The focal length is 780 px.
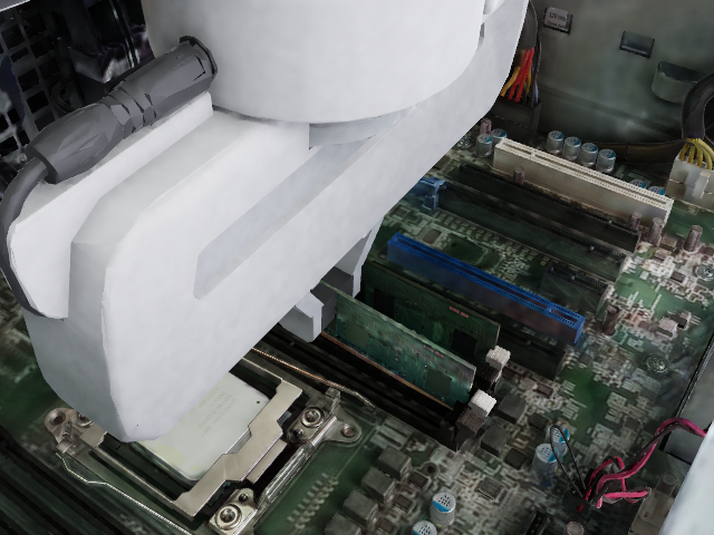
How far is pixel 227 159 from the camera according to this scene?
0.575 ft

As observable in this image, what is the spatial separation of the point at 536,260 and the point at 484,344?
7.3cm

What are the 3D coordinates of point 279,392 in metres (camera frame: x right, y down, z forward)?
(-0.029, 0.046, 0.286)

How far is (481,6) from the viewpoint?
0.189 meters

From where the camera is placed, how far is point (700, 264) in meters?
0.339

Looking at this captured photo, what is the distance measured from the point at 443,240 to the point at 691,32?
5.45 inches

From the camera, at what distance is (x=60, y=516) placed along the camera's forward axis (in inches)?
10.48

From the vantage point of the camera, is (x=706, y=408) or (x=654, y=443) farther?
(x=706, y=408)

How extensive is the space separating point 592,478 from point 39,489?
190 mm

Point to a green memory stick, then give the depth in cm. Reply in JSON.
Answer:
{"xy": [403, 346], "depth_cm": 27.9}

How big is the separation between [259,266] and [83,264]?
0.178 ft

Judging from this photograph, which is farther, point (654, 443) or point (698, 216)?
point (698, 216)

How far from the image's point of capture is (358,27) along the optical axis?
163mm

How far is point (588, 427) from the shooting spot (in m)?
0.285

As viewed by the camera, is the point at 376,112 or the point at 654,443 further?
the point at 376,112

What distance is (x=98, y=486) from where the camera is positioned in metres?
0.266

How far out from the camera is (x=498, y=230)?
13.97 inches

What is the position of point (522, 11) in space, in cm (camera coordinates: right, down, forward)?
(5.7, -8.9, 27.0)
